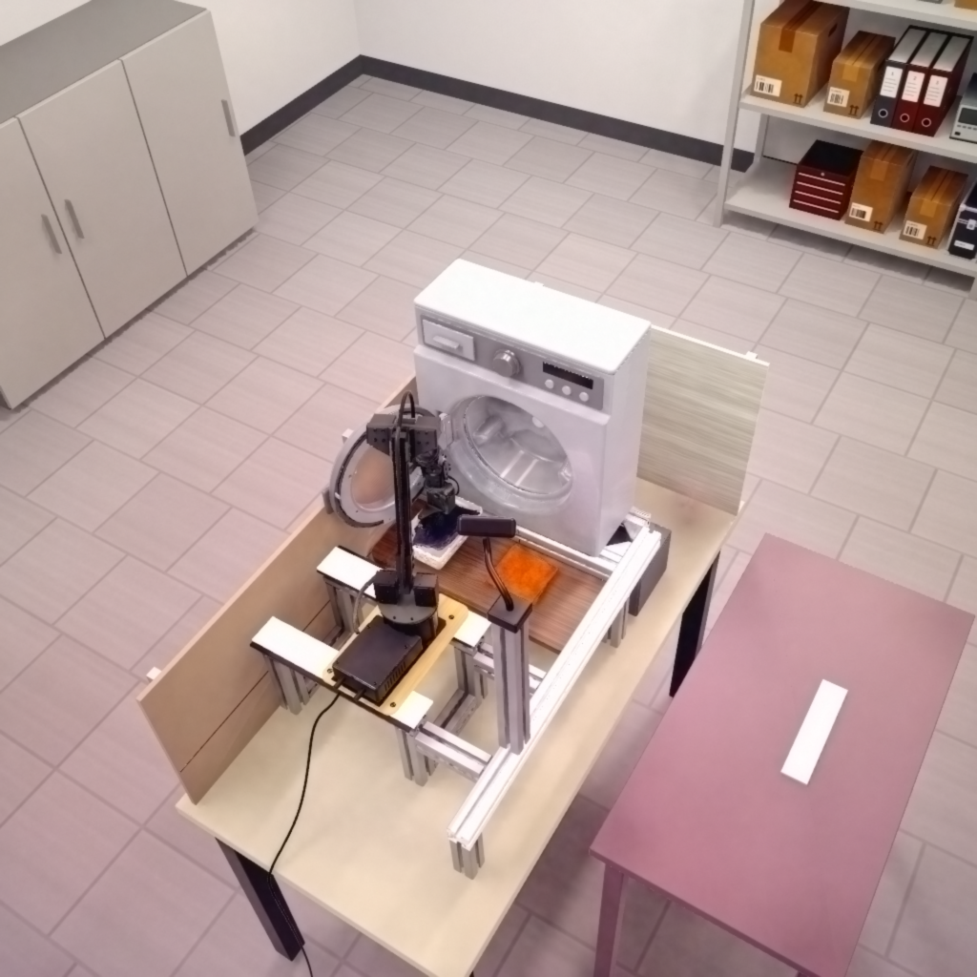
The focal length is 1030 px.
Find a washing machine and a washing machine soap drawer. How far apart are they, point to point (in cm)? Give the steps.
Washing machine: at (579, 371), depth: about 159.5 cm
Washing machine soap drawer: at (447, 336), depth: about 170.0 cm
Difference across the image: about 21.9 cm
Depth difference = 170.0 - 159.5 = 10.5 cm
Total distance = sqrt(difference across the image^2 + depth difference^2) = sqrt(21.9^2 + 10.5^2) = 24.3 cm
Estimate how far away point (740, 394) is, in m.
1.921
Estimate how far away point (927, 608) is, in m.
1.966
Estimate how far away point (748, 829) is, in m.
1.683
